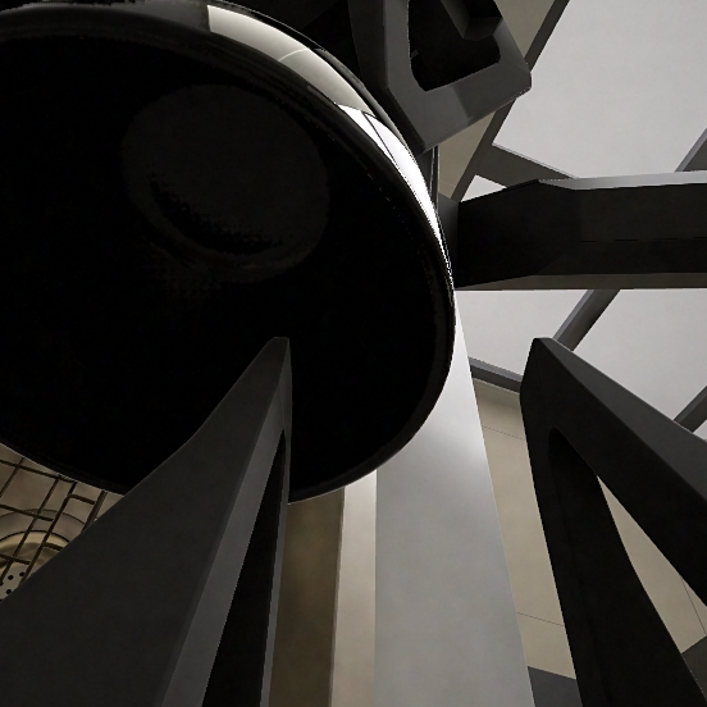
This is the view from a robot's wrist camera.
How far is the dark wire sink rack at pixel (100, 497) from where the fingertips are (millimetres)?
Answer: 290
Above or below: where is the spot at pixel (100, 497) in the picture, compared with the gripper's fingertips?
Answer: Below.
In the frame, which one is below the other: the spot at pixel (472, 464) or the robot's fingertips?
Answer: The spot at pixel (472, 464).
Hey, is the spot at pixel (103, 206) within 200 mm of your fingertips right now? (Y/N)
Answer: Y.
